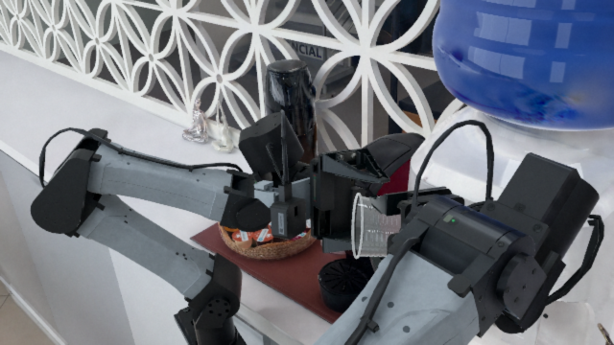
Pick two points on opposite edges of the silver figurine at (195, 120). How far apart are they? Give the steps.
True span: about 11.8 cm
Opposite edges: (195, 100), (195, 141)
Span in pixels = 141 - 100 = 41 px
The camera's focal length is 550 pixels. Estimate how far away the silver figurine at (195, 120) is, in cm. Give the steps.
Distance from the camera = focal length * true span / span in pixels = 550 * 11.8 / 41 = 158.3 cm
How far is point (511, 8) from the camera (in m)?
0.55
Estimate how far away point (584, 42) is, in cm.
52.2
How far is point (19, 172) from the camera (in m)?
1.73
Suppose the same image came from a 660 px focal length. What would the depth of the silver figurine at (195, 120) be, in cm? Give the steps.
Distance from the camera = focal length * true span / span in pixels = 660 * 11.8 / 41 = 190.0 cm
